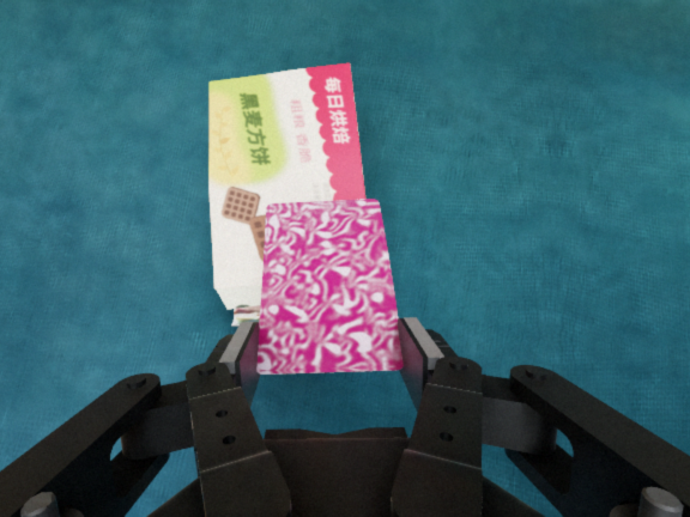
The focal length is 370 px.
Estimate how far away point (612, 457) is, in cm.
7.1
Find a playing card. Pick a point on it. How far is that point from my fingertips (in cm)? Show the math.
Where the fingertips would meet: at (328, 345), depth ≈ 14.9 cm
Playing card: at (345, 299), depth ≈ 15.7 cm
Forward = object depth − fingertip depth = 15.7 − 14.9 = 0.8 cm
Right of the fingertips ≈ 0.8 cm
Down from the fingertips ≈ -1.7 cm
Distance = √(forward² + right² + down²) = √(0.8² + 0.8² + (-1.7)²) = 2.0 cm
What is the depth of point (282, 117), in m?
0.250
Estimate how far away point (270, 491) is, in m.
0.055
